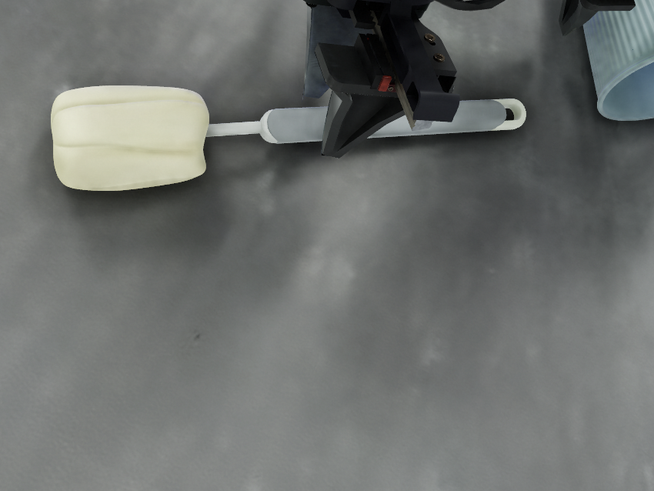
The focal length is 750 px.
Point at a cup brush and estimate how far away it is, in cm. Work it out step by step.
Position in the image: (114, 145)
Endpoints: (189, 90), (189, 179)
Span in pixels = 179 - 90 = 89 px
True span ≈ 4.6 cm
Distance from the camera = focal length · true span / span in pixels = 750 · 4.6 / 89 = 38.8 cm
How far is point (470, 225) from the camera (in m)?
0.438
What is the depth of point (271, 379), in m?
0.393
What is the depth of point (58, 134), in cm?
36.3
